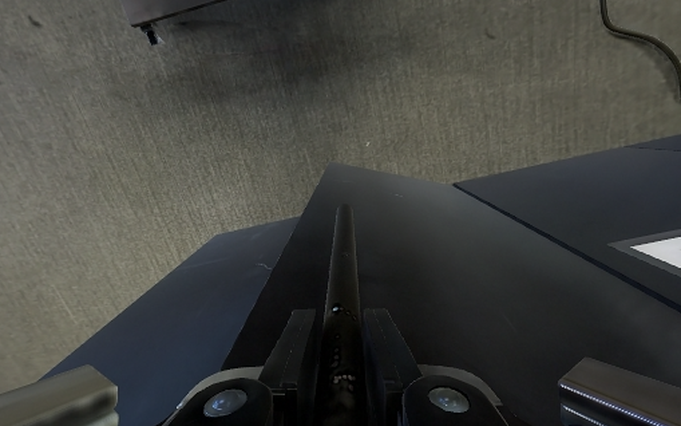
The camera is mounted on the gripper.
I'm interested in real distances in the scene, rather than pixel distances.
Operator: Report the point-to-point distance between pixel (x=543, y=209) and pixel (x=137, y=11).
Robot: 90 cm
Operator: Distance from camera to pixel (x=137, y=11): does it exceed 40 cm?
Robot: Yes
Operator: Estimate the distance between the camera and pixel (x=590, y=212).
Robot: 38 cm
